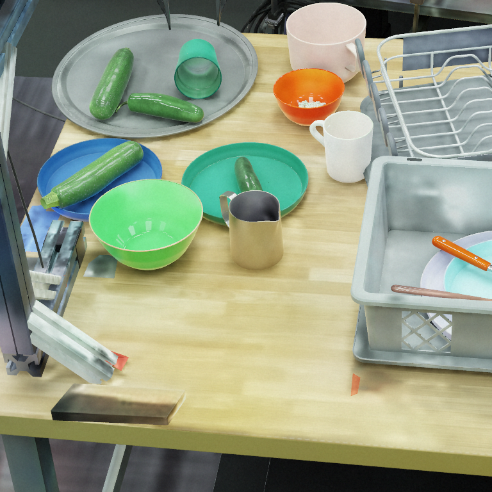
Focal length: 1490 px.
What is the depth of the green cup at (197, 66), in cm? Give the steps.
Actual size ≈ 10.0 cm
Opposite edges: (197, 39), (197, 99)
Apparent size = 99 - 39 = 60 px
Depth = focal length * actual size / apparent size = 1490 * 10.0 / 60 = 248.3 cm
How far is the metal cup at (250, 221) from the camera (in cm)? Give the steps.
Actual size ≈ 10.9 cm
Opposite edges: (248, 191), (255, 270)
Apparent size = sqrt((255 - 248)^2 + (270 - 191)^2) = 79 px
Depth = focal length * actual size / apparent size = 1490 * 10.9 / 79 = 205.6 cm
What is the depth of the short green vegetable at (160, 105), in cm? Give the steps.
Actual size ≈ 3.6 cm
Opposite edges: (159, 117), (162, 94)
Apparent size = sqrt((162 - 159)^2 + (117 - 94)^2) = 23 px
Depth = focal length * actual size / apparent size = 1490 * 3.6 / 23 = 233.2 cm
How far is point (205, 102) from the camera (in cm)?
236.1
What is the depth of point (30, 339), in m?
1.86
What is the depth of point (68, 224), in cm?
214.7
